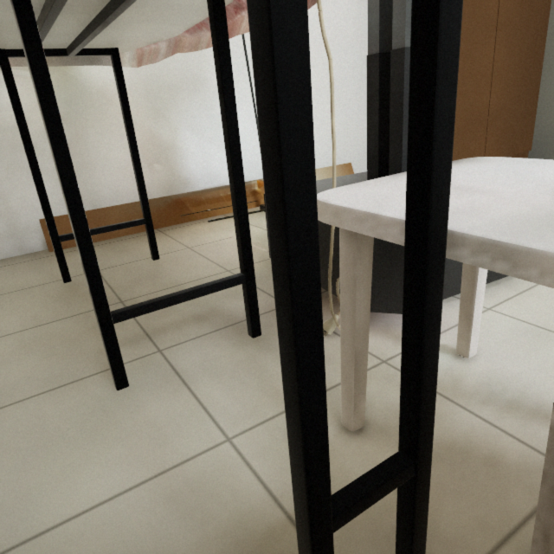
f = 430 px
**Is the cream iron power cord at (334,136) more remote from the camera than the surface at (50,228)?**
no

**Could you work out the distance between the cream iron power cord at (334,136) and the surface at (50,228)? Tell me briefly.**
Estimated: 1046mm.

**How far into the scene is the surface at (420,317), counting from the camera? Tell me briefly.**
Looks like 362mm.

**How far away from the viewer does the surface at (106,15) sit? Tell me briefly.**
Depth: 851mm.

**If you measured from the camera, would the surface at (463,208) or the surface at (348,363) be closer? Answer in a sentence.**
The surface at (463,208) is in front.

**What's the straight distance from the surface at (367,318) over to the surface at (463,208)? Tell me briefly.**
Around 226mm, point to point.

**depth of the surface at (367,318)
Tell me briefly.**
Approximately 611mm.

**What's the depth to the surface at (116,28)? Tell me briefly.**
1060mm or so.

